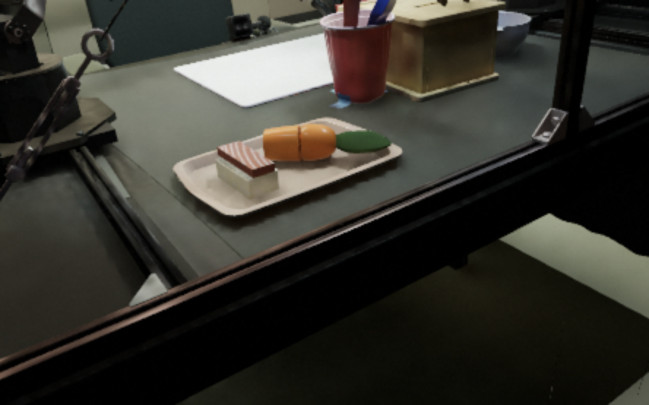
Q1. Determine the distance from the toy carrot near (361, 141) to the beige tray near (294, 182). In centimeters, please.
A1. around 8.6cm

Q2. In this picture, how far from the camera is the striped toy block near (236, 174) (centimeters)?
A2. around 56.2cm

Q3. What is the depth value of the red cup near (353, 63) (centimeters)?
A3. around 73.8cm

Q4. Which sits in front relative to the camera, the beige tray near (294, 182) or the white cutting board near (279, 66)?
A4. the beige tray

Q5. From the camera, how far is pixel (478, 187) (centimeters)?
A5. around 54.8cm

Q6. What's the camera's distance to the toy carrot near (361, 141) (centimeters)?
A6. around 60.3cm

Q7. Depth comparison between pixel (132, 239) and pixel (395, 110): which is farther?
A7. pixel (395, 110)

